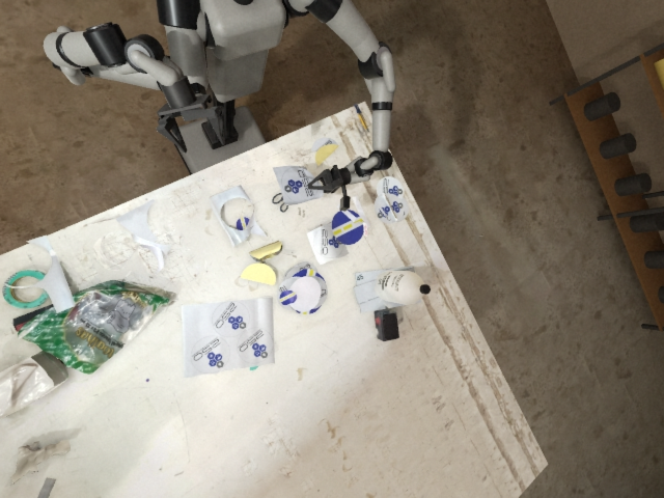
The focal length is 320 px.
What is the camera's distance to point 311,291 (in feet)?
3.808

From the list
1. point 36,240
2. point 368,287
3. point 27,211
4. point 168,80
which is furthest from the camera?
point 27,211

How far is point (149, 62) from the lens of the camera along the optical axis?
59.0cm

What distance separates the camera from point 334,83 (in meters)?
2.299

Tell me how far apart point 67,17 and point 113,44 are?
1.887 metres

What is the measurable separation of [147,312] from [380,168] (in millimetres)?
848

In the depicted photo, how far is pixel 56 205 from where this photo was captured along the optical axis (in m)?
1.725

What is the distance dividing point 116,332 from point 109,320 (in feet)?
0.155

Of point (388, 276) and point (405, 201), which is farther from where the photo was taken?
point (405, 201)

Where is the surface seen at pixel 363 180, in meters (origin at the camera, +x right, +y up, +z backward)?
(0.105, 0.228, -1.057)

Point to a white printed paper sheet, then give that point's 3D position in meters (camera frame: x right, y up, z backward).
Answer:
(295,180), at (-0.116, 0.218, -1.010)

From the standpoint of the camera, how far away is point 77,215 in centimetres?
175.2

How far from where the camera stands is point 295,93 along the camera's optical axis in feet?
7.213

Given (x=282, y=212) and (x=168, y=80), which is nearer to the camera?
(x=168, y=80)

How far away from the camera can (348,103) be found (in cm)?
232.3

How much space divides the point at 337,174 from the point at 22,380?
3.335 feet

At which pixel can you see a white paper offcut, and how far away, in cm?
[231,193], 110.2 cm

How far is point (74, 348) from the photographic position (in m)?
0.904

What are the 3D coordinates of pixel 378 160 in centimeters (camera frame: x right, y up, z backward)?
(14.6, 28.1, -101.1)
